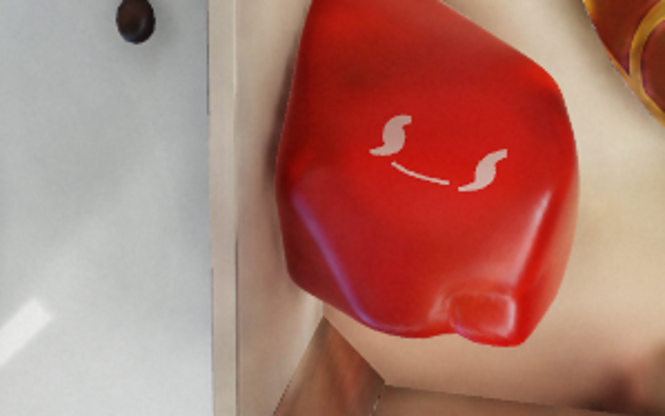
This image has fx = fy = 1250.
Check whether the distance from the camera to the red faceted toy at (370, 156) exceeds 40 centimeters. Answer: Nope.
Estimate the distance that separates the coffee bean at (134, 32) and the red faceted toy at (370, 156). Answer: Roughly 7.6 centimeters.
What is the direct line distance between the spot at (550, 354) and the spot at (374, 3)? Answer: Roughly 8.5 centimeters.
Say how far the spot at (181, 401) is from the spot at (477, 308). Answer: Roughly 10.6 centimeters.
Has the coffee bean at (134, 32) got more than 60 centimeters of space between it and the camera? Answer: Nope.
